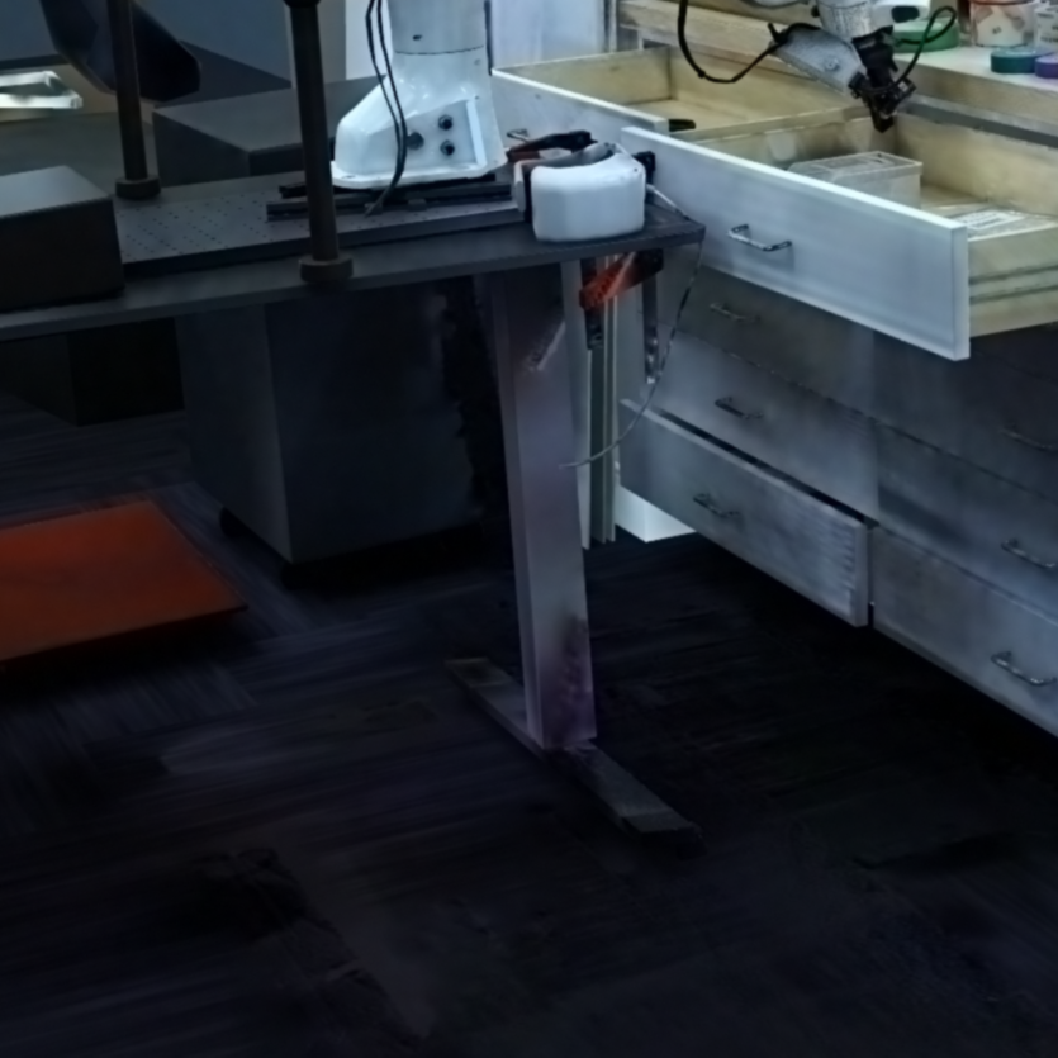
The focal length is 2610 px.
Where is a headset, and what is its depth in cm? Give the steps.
Pixel: (584, 203)
Opposite edges: (518, 209), (647, 180)
Span in pixels = √((647 − 518)² + (209 − 180)²) = 132 px
Physical span ≈ 14.6 cm
Depth = focal length × physical span / span in pixels = 2610 × 14.6 / 132 = 288.7 cm
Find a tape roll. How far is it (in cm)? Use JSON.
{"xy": [990, 14], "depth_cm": 325.2}
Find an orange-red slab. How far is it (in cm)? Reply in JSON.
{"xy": [84, 598], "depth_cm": 387.2}
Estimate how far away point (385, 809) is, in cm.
326.5
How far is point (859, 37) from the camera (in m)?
3.063
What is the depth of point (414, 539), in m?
4.303
